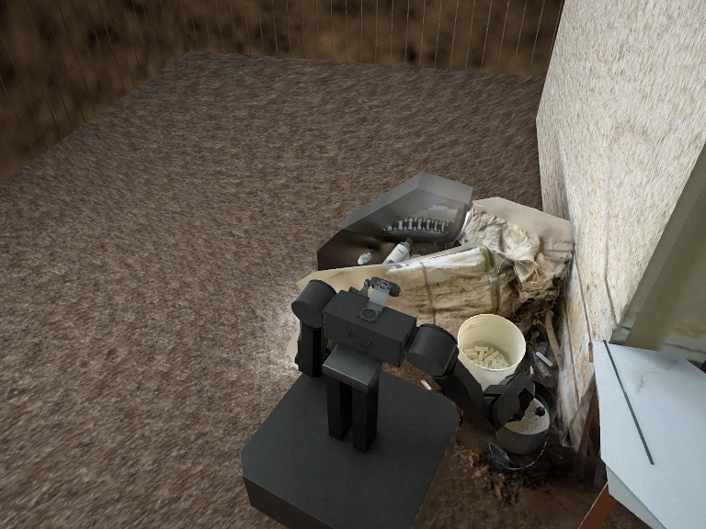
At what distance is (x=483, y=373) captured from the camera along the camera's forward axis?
6.513 ft

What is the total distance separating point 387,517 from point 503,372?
2.302 feet

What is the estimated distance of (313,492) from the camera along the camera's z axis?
1.65m

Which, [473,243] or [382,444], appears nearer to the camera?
[382,444]

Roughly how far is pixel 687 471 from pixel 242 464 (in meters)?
1.28

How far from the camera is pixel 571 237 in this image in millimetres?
2313

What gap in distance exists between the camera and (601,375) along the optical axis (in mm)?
1556

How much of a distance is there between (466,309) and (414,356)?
0.86 m

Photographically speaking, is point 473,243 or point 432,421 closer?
point 432,421

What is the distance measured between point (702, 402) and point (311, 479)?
1185mm

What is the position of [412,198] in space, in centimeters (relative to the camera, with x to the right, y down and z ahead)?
(27.5, -30.5, 241.6)

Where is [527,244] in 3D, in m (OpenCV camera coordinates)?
(0.728, -0.083, 2.176)

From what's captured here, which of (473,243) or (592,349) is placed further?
(473,243)

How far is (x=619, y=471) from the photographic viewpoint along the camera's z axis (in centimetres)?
130.2

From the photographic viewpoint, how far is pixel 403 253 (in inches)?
97.04

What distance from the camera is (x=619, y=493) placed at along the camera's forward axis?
1262 mm

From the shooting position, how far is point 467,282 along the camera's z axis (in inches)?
88.36

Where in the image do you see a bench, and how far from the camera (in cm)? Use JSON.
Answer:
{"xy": [671, 500], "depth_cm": 124.2}
